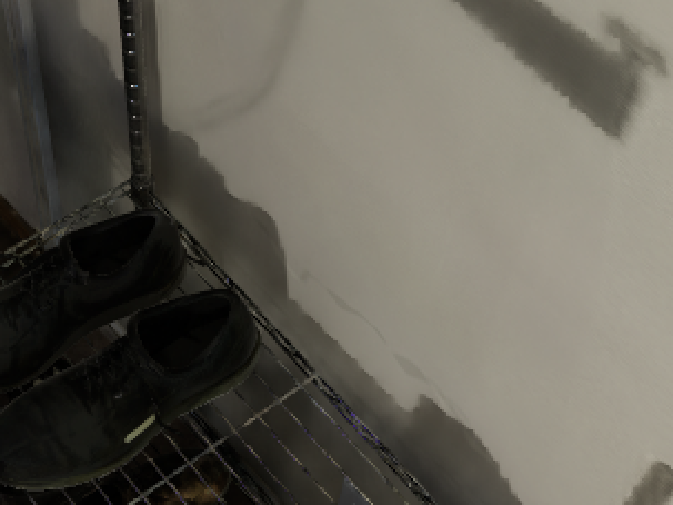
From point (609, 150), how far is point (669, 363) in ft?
0.606

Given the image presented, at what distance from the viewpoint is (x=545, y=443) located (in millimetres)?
1187

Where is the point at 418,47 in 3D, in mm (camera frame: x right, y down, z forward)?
(64, -160, 1014)

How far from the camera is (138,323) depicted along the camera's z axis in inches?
51.73

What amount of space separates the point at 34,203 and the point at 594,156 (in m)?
1.291

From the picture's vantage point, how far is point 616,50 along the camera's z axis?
848 mm

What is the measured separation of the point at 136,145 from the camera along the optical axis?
1442 millimetres

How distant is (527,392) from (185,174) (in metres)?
0.531

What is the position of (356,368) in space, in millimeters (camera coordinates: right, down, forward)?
(22, 129, 1416)

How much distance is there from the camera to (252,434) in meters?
1.798

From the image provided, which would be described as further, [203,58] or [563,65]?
[203,58]

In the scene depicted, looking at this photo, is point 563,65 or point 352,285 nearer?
point 563,65

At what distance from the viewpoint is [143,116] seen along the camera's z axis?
1405 millimetres

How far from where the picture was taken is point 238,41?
1.231 m

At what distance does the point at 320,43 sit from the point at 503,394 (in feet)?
1.204

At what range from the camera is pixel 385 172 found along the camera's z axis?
1.151 meters

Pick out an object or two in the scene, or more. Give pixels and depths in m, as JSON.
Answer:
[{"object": "dark shoe", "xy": [23, 446], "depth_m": 1.232}]
